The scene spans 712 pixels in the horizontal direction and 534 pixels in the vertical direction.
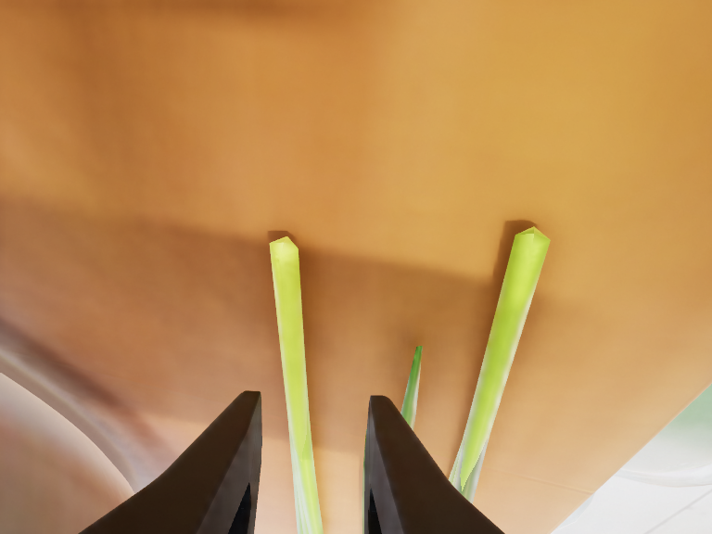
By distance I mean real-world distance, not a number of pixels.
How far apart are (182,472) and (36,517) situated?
0.074m

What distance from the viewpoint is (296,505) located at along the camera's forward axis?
0.650 feet

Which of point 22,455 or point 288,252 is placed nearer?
point 288,252

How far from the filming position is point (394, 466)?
0.085 meters

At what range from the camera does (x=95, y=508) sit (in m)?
0.156

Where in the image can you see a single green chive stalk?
(288, 336)

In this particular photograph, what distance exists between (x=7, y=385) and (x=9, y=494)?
0.031 m

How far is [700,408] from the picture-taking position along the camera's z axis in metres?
0.479

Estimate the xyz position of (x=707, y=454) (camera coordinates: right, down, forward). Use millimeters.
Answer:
(271, 144, 535)

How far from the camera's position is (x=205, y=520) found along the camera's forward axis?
7.2cm

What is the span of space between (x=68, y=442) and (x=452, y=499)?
0.378 ft

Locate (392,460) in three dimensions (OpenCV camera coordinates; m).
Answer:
(0.005, 0.024, 0.087)

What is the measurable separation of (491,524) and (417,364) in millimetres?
41

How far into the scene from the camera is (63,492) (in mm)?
147

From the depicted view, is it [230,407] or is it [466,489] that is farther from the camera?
[466,489]

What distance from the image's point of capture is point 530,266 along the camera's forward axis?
82mm

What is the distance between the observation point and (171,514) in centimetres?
7.1

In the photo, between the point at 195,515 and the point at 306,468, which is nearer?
the point at 195,515
